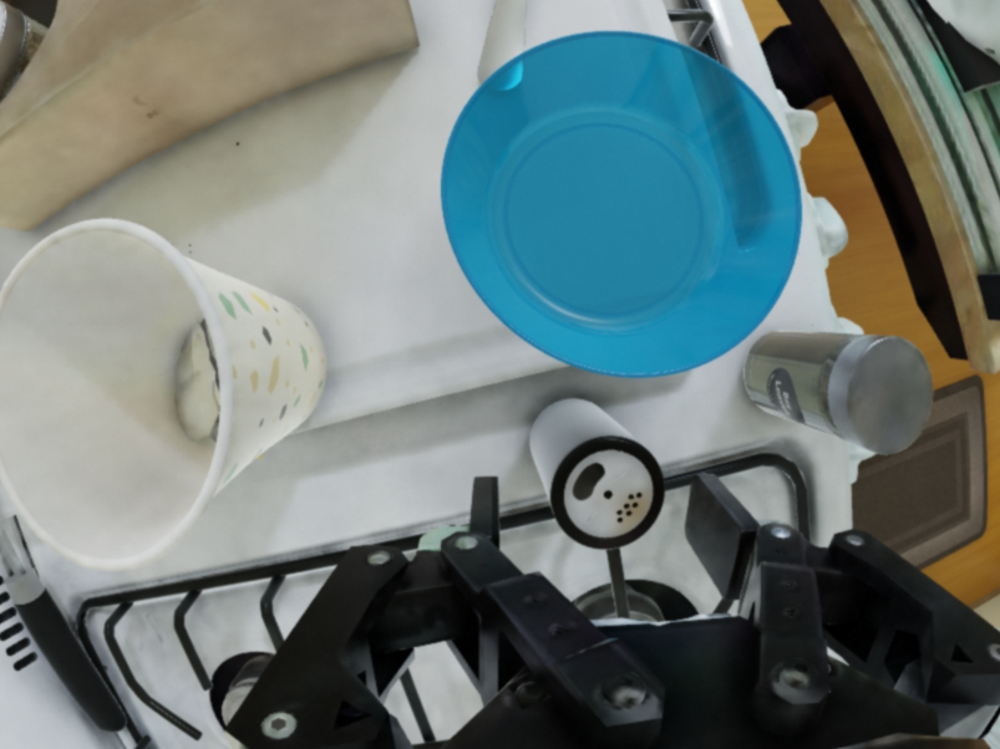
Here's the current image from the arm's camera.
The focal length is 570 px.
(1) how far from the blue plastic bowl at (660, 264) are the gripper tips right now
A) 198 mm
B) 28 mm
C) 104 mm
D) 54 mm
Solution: C) 104 mm
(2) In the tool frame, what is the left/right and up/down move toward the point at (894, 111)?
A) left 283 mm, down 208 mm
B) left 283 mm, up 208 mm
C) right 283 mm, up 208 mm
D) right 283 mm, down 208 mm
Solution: C) right 283 mm, up 208 mm
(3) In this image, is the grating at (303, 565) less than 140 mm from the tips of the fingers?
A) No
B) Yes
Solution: A) No
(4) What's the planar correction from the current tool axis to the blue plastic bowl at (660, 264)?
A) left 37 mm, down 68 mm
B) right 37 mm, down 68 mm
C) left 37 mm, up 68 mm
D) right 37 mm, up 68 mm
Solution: D) right 37 mm, up 68 mm
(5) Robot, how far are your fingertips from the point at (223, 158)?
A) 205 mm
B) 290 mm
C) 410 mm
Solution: A) 205 mm
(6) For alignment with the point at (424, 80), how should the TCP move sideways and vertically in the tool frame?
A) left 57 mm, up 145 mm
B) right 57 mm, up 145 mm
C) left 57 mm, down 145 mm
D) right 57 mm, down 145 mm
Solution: A) left 57 mm, up 145 mm
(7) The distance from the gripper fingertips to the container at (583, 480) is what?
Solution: 13 mm.
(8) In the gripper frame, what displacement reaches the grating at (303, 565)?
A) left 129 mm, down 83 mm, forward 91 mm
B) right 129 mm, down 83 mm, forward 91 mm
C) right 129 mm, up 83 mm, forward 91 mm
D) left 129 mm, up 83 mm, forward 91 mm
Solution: A) left 129 mm, down 83 mm, forward 91 mm
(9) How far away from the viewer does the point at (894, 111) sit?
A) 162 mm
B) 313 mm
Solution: B) 313 mm
